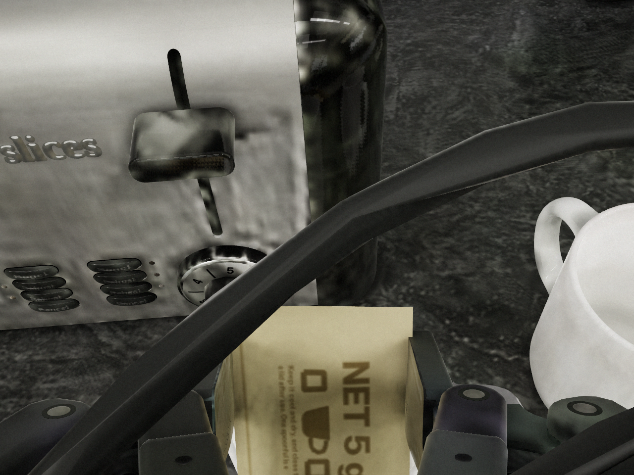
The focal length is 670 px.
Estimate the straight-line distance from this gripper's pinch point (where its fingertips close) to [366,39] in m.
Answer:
0.121

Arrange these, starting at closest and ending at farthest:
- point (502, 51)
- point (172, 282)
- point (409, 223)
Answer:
point (172, 282), point (409, 223), point (502, 51)

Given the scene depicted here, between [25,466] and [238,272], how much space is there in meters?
0.202

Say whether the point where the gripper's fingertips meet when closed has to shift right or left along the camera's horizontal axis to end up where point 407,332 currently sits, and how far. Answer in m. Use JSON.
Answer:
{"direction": "right", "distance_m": 0.021}

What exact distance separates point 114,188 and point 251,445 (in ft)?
0.449

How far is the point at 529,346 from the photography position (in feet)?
1.132

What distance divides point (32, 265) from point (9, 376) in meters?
0.078

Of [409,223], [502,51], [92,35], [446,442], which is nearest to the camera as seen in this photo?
[446,442]

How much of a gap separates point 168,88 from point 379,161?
10.3 centimetres

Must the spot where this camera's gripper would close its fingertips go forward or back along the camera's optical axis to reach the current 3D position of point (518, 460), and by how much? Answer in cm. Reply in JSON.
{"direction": "back", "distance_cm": 5.4}

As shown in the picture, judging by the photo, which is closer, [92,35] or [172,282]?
[92,35]

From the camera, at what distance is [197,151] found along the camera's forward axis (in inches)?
8.80

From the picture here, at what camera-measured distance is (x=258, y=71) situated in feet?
0.754

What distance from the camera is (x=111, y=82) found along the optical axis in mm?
230

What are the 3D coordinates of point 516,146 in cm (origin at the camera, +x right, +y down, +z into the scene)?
(1.6, -0.7, 5.4)

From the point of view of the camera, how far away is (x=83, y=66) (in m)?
0.227

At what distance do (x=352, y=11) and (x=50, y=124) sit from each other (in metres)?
0.114

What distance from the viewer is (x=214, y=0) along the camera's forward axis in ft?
0.736

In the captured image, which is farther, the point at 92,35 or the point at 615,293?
the point at 615,293

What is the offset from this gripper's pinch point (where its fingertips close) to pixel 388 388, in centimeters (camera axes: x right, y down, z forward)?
(1.7, 0.4, -0.7)

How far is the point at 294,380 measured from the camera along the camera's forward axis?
165 mm

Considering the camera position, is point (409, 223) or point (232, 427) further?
point (409, 223)

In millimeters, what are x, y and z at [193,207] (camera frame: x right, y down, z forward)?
(-52, -13, 281)

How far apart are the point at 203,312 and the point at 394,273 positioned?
32.4 centimetres

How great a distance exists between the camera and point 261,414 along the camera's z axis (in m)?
0.168

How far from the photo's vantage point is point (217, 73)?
23.0cm

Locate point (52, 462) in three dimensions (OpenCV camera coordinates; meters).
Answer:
(-0.022, 0.018, 0.055)
